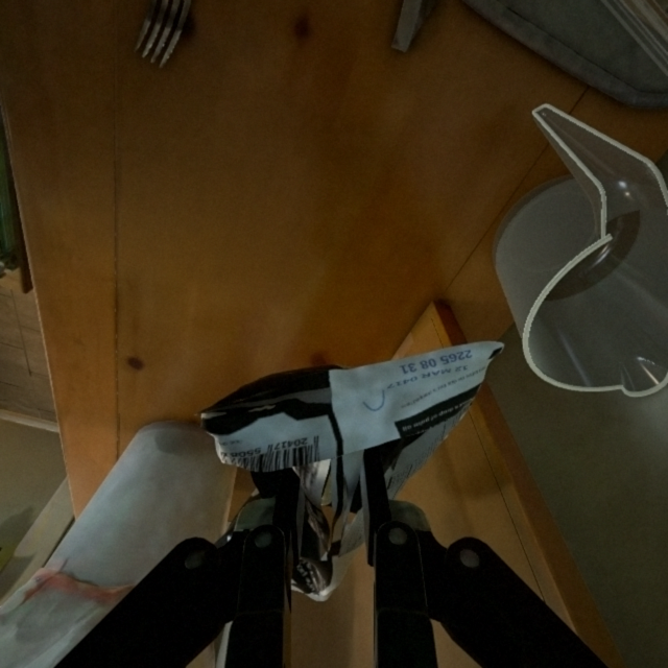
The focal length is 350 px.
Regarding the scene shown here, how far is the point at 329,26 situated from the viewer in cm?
22.6

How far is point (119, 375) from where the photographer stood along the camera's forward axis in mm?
439

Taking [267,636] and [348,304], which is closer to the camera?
[267,636]

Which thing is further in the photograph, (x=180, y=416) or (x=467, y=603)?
(x=180, y=416)

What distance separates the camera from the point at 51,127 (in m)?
0.269

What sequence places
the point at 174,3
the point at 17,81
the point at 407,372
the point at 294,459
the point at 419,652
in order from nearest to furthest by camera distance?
the point at 419,652, the point at 294,459, the point at 407,372, the point at 174,3, the point at 17,81

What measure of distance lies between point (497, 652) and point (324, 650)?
1.219ft

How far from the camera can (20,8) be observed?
22.7cm

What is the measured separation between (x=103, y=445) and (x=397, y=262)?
0.522 meters

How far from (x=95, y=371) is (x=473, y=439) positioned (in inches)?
17.31

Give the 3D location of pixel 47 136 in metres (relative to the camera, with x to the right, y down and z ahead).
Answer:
(-0.223, -0.154, 0.273)

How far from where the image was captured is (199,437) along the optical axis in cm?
48.5

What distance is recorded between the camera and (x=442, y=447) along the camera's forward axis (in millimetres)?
273

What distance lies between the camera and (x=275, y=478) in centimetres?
15.9

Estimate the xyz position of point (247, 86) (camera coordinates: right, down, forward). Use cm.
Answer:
(-6.1, -17.5, 24.8)

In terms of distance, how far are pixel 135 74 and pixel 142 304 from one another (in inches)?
8.06

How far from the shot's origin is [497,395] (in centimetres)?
40.4

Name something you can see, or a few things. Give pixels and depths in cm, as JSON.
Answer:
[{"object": "clear plastic jug", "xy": [571, 317], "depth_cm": 29.7}]
